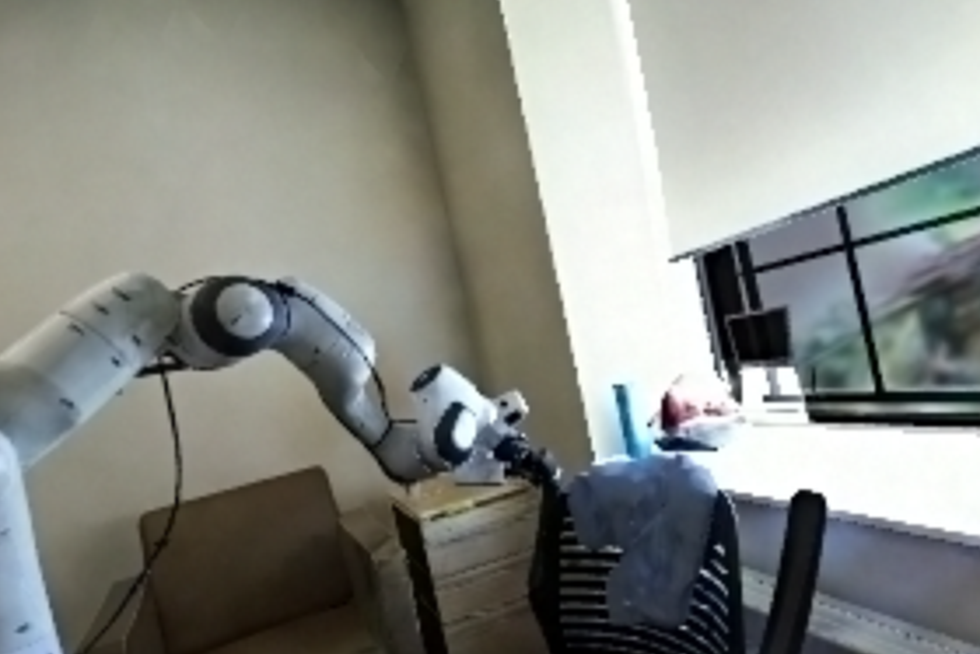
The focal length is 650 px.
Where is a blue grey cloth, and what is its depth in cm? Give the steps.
Location: (666, 487)
Opposite edges: (638, 458), (651, 625)
Size in pixels = √((651 - 638)² + (625 - 458)²) = 168 px
Real size ≈ 27.9 cm
Depth = focal length × real size / size in pixels = 650 × 27.9 / 168 = 107.9 cm
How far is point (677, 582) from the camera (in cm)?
93.9
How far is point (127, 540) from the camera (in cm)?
219.7
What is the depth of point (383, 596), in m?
1.72
